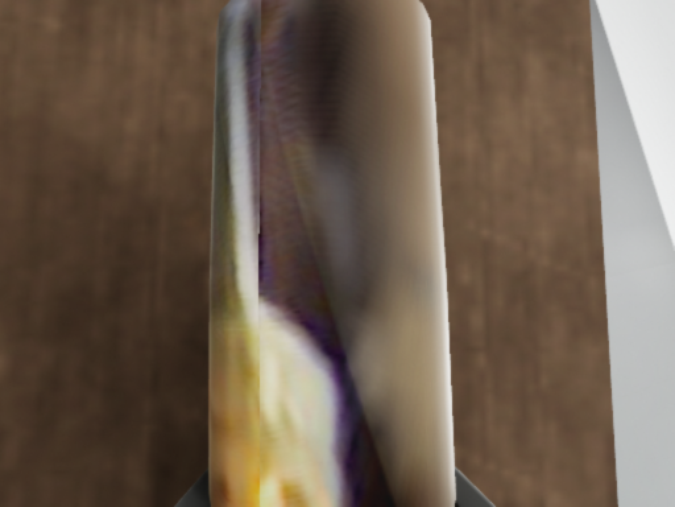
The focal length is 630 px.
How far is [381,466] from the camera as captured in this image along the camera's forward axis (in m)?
0.079

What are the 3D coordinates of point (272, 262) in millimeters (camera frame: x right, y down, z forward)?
(-9, 1, 82)

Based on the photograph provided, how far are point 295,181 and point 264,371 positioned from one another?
25mm

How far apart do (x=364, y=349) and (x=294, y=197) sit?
2.2cm

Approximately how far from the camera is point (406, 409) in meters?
0.082

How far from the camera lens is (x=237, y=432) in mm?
83

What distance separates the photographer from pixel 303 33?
3.37 inches

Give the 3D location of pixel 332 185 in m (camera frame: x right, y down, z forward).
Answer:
(-0.001, -0.009, 0.082)

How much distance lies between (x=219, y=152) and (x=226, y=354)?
0.097 feet

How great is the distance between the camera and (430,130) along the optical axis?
0.093 meters

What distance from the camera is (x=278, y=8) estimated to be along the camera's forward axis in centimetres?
8.7

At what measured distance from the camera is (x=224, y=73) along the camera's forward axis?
93 millimetres

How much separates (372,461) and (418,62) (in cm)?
5.6

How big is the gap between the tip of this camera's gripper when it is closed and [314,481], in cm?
3.5

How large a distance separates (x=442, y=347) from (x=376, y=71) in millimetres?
40

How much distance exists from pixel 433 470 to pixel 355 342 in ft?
0.069

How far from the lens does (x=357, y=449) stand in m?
0.078

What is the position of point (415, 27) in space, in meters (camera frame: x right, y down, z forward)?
(0.012, -0.034, 0.093)

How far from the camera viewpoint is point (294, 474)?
78 millimetres

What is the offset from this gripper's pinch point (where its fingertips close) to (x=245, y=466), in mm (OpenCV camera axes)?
(-11, -14, -28)
